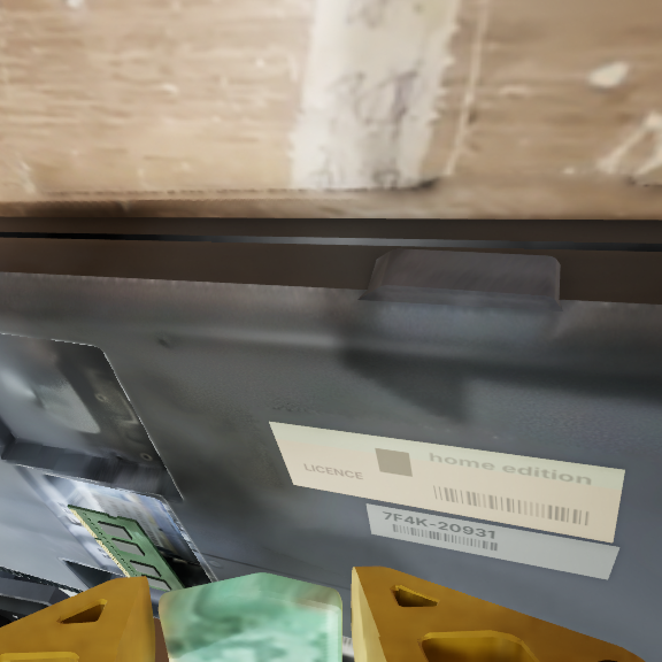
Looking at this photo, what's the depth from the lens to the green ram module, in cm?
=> Approximately 24.6cm.
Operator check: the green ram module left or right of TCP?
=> Left, judging by the image.
